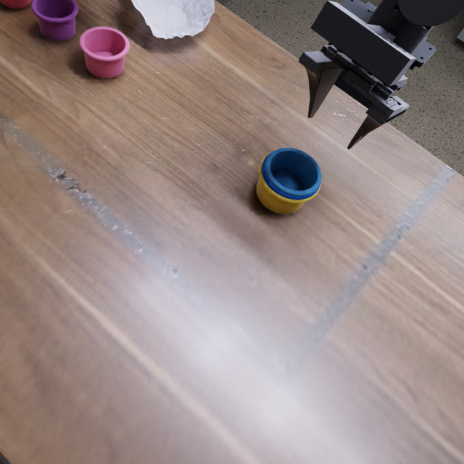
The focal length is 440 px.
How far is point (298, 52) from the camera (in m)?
2.184
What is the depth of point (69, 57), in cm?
68.7
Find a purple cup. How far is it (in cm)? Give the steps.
Position in the image: (47, 7)
Endpoints: (37, 17), (74, 17)
Size in the image = 74 - 37 = 37 px
Real size ≈ 5.4 cm
Depth = focal length * real size / size in the image = 440 * 5.4 / 37 = 64.2 cm
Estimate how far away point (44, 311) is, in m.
0.497
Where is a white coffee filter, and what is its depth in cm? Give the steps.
Position in the image: (186, 14)
Endpoints: (135, 8), (214, 8)
Size in the image = 214 - 135 = 79 px
Real size ≈ 13.3 cm
Depth = focal length * real size / size in the image = 440 * 13.3 / 79 = 74.1 cm
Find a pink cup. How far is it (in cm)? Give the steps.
Position in the image: (112, 42)
Endpoints: (104, 26), (104, 78)
Size in the image = 78 - 26 = 52 px
Real size ≈ 7.6 cm
Depth = focal length * real size / size in the image = 440 * 7.6 / 52 = 64.3 cm
